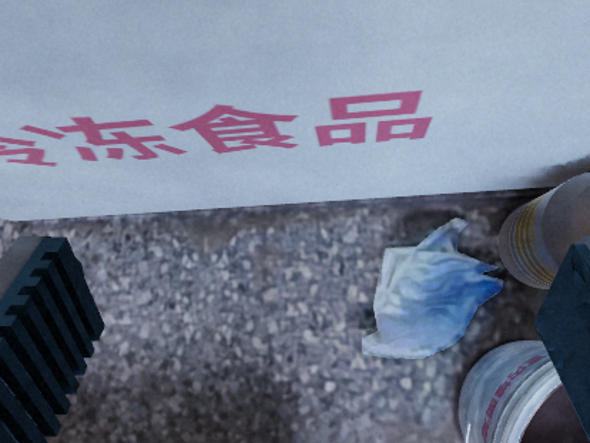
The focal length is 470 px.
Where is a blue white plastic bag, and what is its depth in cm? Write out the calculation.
Position in the image: (413, 324)
Edge pixels: (374, 315), (493, 265)
Span in the image = √((493 - 374)² + (315 - 265)²) = 129 px
Physical span ≈ 23.4 cm
Depth = focal length × physical span / span in the image = 470 × 23.4 / 129 = 85.3 cm
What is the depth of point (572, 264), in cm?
8.1
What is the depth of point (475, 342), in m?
0.849
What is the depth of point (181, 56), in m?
0.330
